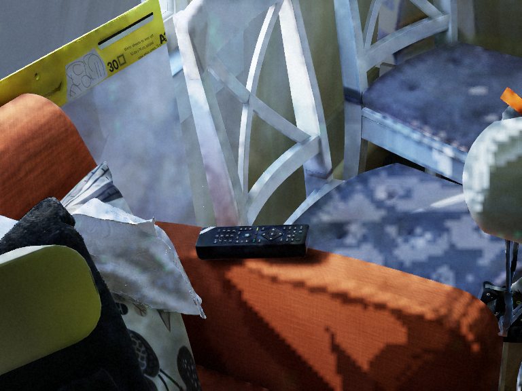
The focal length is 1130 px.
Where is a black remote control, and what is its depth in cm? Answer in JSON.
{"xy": [211, 237], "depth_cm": 163.7}
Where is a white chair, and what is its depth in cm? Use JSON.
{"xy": [444, 20], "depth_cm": 261.8}
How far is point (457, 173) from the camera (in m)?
2.31
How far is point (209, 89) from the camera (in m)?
1.81
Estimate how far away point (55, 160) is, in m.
1.58
